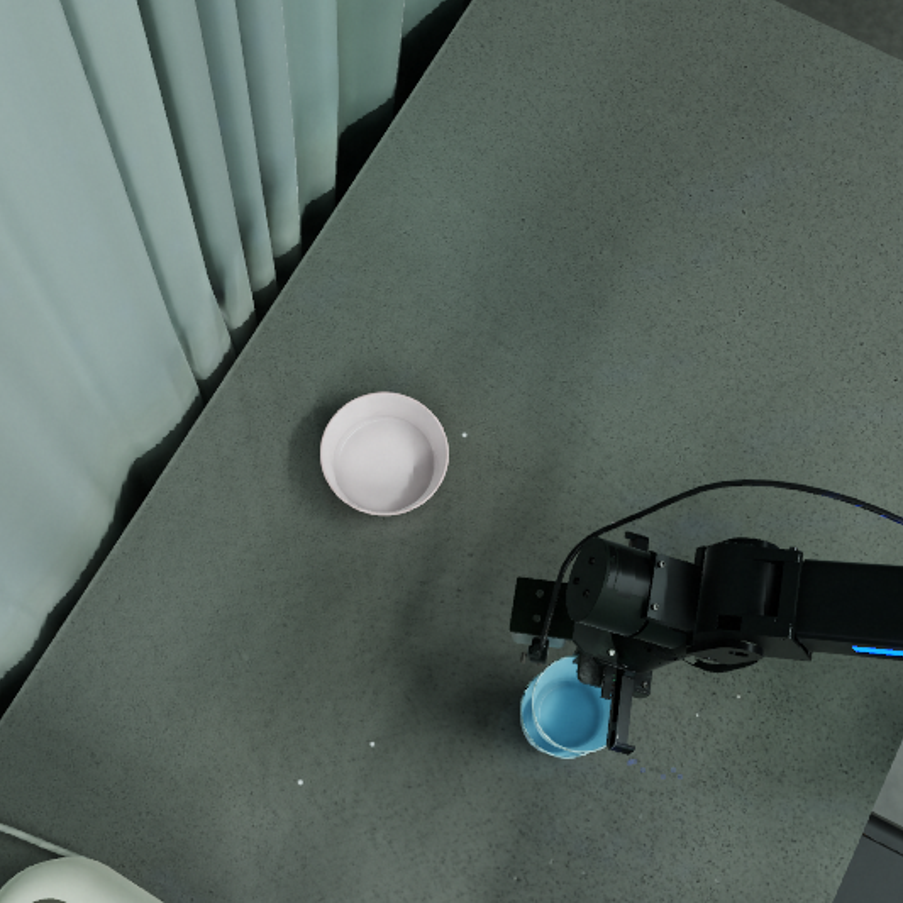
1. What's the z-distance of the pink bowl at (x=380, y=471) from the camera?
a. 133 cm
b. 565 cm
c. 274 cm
a. 133 cm
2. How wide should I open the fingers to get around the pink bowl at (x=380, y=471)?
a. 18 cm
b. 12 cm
b. 12 cm
